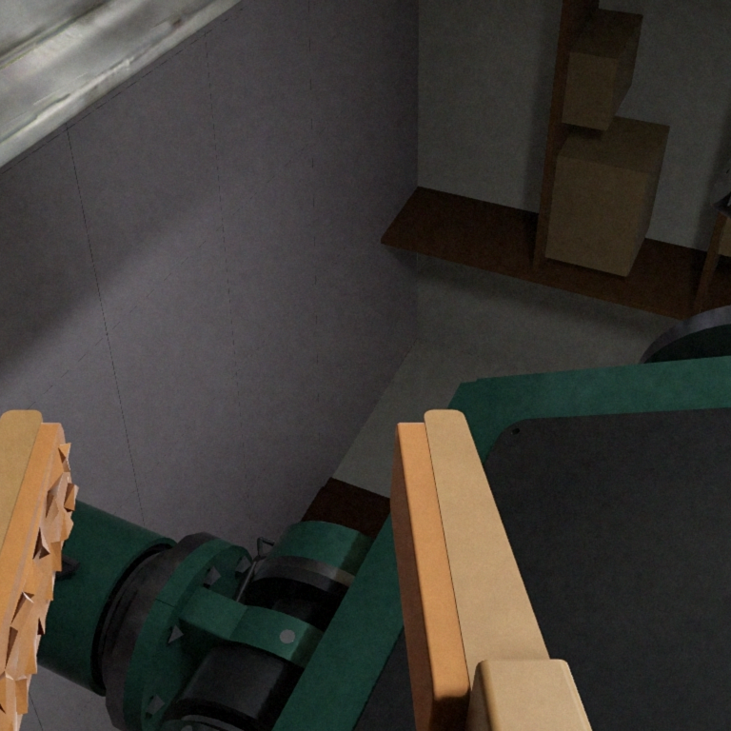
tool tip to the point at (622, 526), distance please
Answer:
34.1 cm
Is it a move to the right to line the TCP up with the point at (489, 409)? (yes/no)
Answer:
yes
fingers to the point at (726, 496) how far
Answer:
34.2 cm
